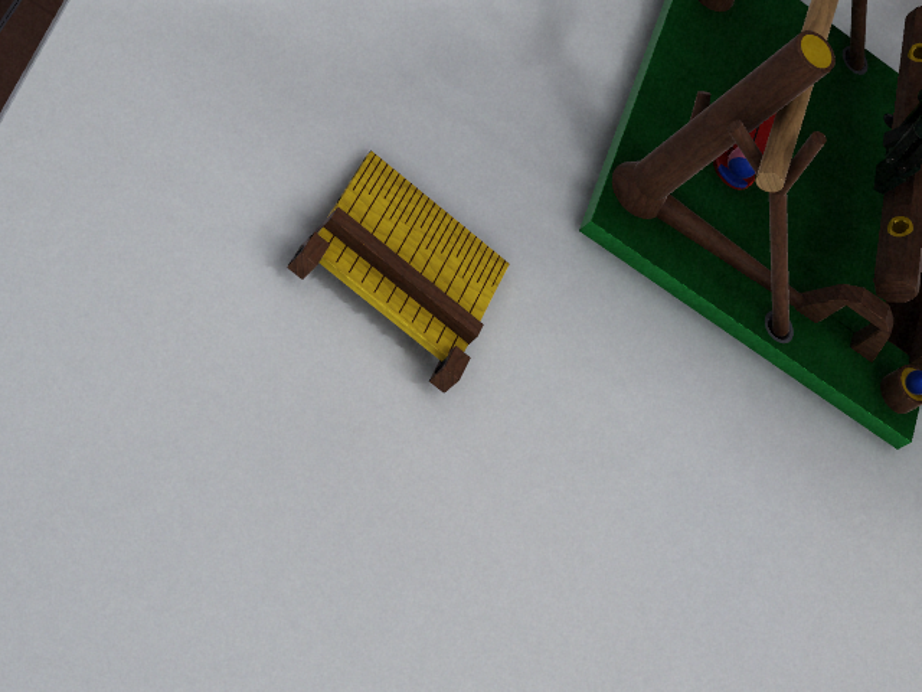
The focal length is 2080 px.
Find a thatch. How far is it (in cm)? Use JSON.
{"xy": [434, 258], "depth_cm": 105.8}
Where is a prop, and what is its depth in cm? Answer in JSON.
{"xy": [855, 35], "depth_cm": 126.2}
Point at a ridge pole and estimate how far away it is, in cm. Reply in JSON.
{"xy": [780, 144], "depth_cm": 104.0}
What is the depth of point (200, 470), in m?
0.953
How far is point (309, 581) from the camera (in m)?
0.957
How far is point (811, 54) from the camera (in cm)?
102.2
